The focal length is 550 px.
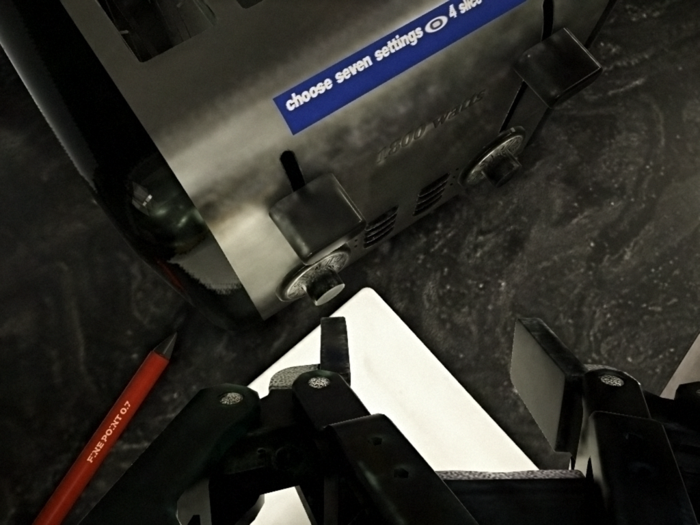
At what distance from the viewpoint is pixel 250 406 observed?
4.39 inches

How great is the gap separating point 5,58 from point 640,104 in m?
0.509

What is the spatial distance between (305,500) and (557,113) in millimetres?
397

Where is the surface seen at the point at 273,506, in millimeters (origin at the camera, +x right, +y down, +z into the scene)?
(-45, 145, 329)

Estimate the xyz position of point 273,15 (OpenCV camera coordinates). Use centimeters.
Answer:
(-3.2, -10.1, 22.6)

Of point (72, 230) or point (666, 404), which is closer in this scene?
point (666, 404)

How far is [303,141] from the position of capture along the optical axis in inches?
8.73

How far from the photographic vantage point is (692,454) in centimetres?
11.7

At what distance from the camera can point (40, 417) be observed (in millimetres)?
353

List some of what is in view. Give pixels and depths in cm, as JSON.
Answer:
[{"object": "red pen", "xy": [76, 486], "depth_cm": 32.9}]

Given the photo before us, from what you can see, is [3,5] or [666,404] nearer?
[666,404]

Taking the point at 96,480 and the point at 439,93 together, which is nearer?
the point at 439,93

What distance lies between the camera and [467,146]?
32.0cm

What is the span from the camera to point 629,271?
390 millimetres

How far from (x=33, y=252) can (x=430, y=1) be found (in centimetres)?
32.0

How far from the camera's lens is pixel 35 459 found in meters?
0.345

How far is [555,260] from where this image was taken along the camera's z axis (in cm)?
39.2

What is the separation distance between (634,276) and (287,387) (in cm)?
33.8
